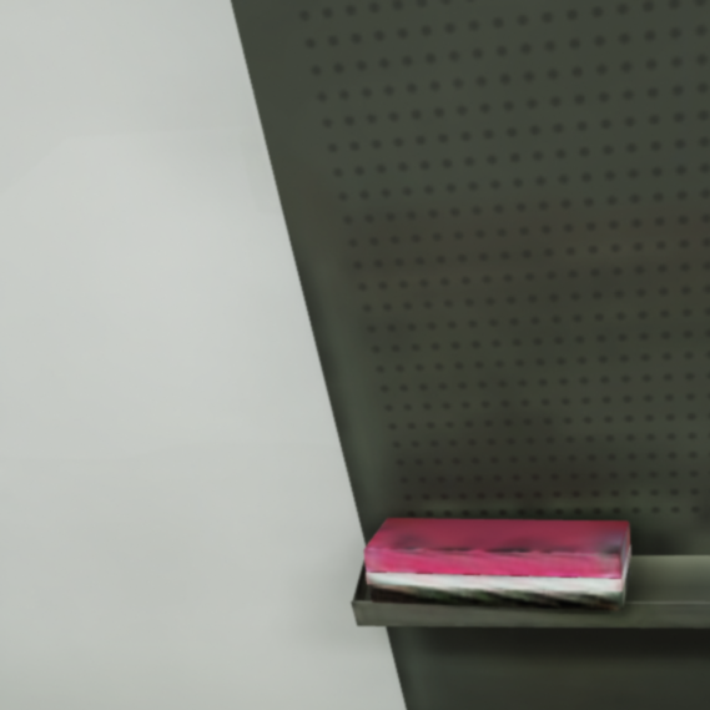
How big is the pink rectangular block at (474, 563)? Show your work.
Physical size ~ 13.5 cm
Edges: (364, 562), (629, 566)
Size in pixels = sqrt((629 - 364)**2 + (566 - 562)**2) = 265 px
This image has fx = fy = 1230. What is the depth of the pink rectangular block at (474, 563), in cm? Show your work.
Depth = focal length * physical size / size in pixels = 1230 * 13.5 / 265 = 62.7 cm
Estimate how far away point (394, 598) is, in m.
0.638
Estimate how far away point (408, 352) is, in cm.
60.7
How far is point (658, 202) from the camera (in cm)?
53.7
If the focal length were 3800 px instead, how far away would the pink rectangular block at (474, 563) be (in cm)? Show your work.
Depth = focal length * physical size / size in pixels = 3800 * 13.5 / 265 = 193.6 cm
